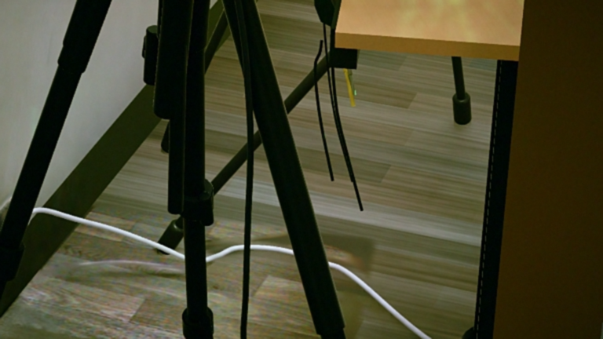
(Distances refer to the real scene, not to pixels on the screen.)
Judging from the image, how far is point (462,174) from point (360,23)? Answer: about 1.29m
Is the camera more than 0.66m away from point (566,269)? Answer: yep
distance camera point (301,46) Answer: about 4.16m
